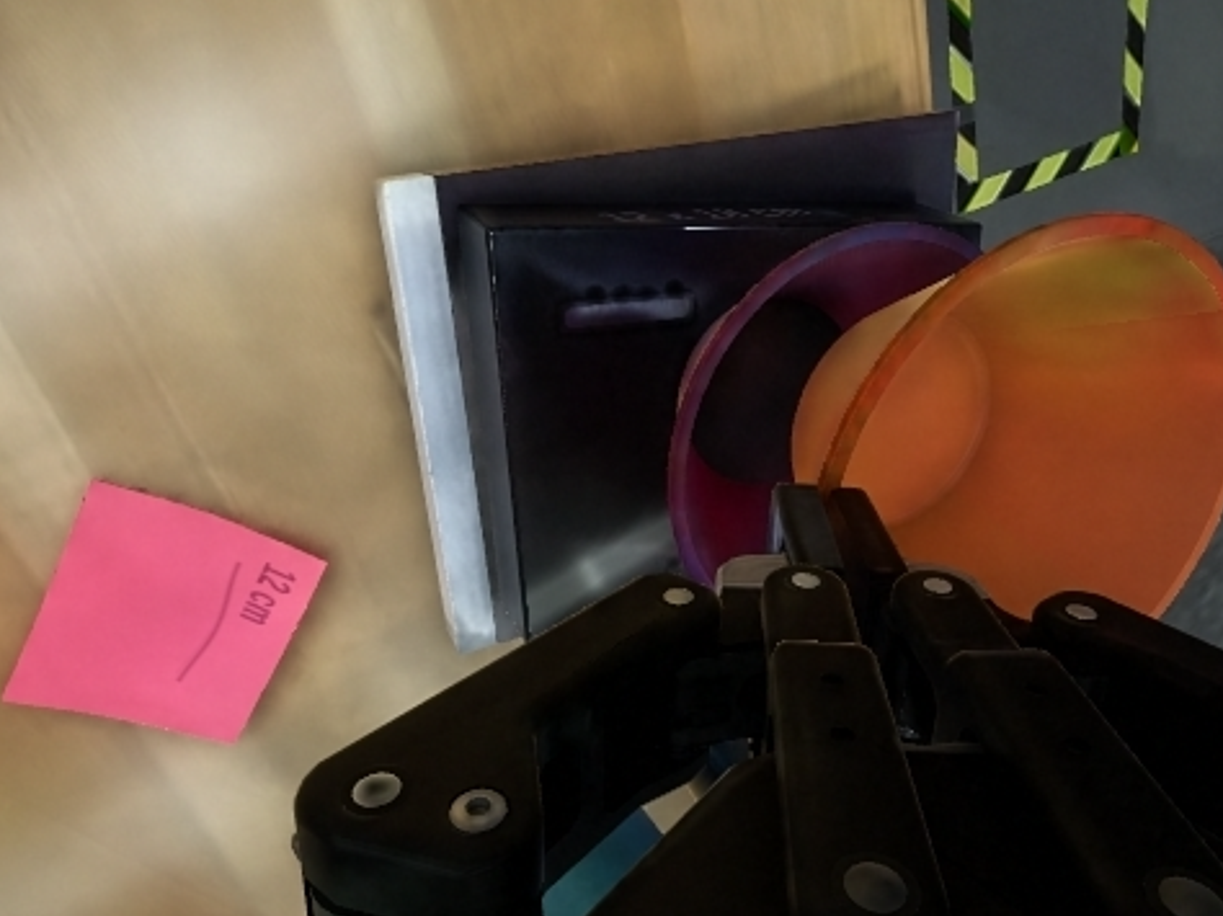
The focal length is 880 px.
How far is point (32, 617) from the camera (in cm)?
25.7
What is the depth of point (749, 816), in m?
0.08
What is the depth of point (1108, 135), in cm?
172.5
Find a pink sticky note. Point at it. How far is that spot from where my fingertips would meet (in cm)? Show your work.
Where the fingertips would meet: pixel (814, 530), depth: about 16.9 cm
Pink sticky note: pixel (210, 584), depth: about 27.3 cm
Forward = object depth - fingertip depth = 27.3 - 16.9 = 10.4 cm
Right of the fingertips: about -17.3 cm
Down from the fingertips: about 2.4 cm
Straight-line distance = sqrt(forward^2 + right^2 + down^2) = sqrt(10.4^2 + (-17.3)^2 + 2.4^2) = 20.3 cm
